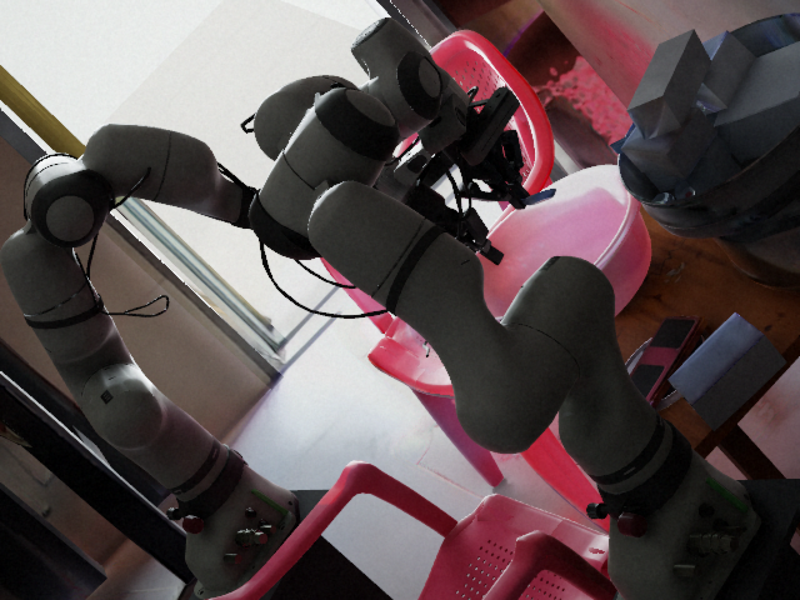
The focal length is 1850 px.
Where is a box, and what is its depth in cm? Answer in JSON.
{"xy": [710, 373], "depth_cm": 238.3}
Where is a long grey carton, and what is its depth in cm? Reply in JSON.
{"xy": [684, 58], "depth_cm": 250.8}
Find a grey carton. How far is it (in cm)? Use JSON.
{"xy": [678, 148], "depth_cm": 246.8}
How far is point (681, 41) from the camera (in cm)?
253.0
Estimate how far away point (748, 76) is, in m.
2.560
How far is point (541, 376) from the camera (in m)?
2.047
